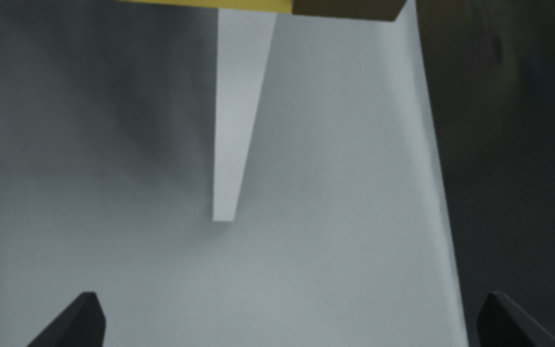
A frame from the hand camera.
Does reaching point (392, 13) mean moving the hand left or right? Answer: right
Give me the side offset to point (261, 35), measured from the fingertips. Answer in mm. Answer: 15 millimeters to the left
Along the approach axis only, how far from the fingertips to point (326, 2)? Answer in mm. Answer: roughly 143 millimeters
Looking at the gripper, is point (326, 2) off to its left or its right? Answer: right
